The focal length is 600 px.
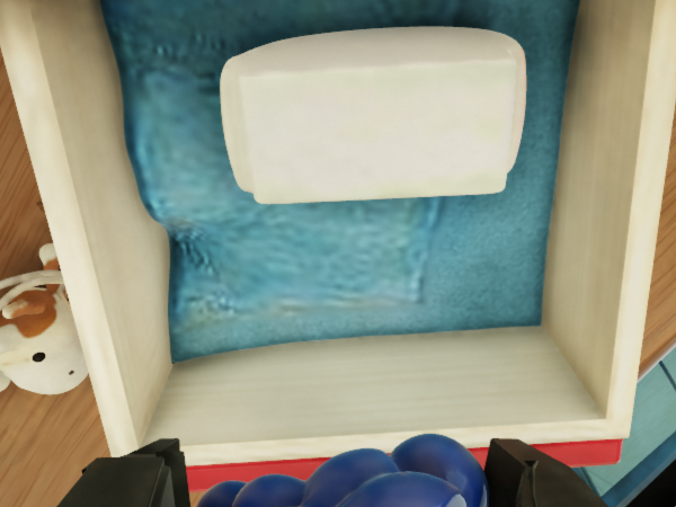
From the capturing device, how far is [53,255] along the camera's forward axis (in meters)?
0.193

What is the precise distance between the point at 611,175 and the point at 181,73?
0.297 ft

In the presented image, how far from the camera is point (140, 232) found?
141 mm

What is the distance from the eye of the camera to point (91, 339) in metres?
0.119

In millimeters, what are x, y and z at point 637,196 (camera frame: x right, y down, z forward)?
(54, -10, 109)

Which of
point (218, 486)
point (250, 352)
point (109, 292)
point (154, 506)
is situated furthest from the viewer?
point (250, 352)

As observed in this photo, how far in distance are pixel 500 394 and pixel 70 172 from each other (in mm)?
101

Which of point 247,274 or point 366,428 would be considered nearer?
point 366,428

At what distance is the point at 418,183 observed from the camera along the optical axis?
0.111 meters

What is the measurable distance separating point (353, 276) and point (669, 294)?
0.127m

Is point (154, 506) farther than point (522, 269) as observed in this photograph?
No

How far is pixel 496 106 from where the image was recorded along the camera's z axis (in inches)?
4.09

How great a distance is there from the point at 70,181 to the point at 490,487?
8.6 centimetres

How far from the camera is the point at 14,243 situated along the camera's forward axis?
0.663 ft

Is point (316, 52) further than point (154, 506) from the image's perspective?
Yes

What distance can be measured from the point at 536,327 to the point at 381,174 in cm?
7.9

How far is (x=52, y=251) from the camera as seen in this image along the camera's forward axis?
7.58 inches

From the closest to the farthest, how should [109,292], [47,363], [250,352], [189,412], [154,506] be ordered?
[154,506] → [109,292] → [189,412] → [250,352] → [47,363]

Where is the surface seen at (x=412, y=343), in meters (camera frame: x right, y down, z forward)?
(0.020, 0.024, 0.161)

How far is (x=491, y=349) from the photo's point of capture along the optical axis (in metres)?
0.156

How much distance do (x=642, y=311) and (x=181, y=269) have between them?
0.109 m

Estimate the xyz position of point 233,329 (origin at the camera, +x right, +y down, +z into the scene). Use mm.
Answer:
(-28, 20, 159)

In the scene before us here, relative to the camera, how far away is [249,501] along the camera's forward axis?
8.1 centimetres
